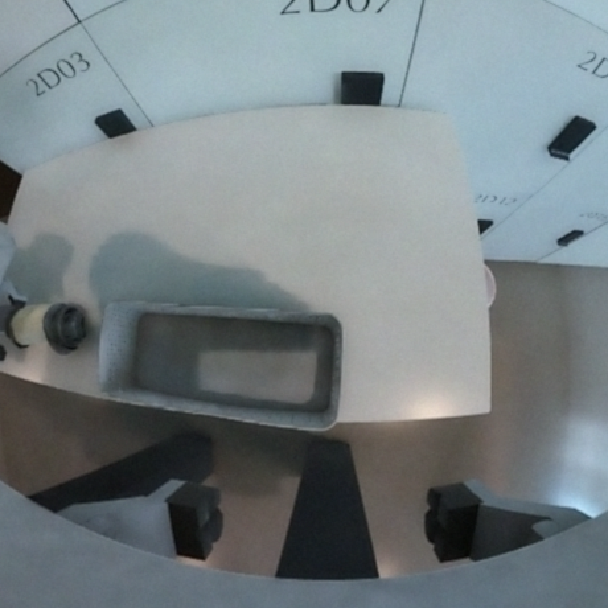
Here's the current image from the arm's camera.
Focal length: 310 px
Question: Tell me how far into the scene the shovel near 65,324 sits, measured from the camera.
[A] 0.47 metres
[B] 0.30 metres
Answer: [B] 0.30 metres

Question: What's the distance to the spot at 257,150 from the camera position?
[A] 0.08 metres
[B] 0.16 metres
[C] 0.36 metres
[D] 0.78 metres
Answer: [C] 0.36 metres

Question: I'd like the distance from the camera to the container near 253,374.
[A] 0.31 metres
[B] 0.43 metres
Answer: [A] 0.31 metres

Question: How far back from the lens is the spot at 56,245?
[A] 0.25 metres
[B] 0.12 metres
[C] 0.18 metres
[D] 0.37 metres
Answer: [D] 0.37 metres

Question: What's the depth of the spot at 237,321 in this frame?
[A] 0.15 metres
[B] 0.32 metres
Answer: [B] 0.32 metres

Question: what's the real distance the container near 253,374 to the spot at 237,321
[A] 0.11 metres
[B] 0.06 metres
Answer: [B] 0.06 metres

